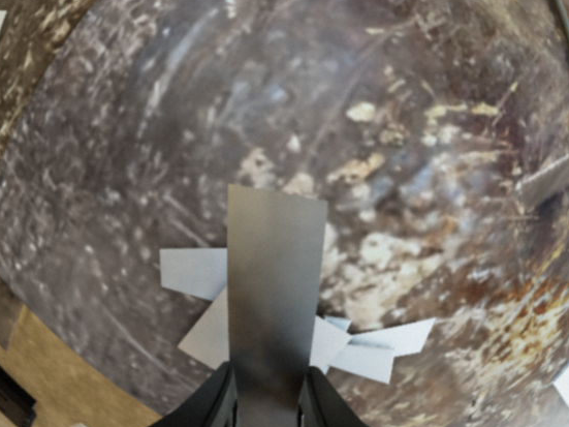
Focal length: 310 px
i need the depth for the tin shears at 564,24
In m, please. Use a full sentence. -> The tin shears at 564,24 has a depth from the camera of 0.116 m.
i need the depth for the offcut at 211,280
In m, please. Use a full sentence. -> The offcut at 211,280 has a depth from the camera of 0.162 m.
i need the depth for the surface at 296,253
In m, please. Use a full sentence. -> The surface at 296,253 has a depth from the camera of 0.074 m.
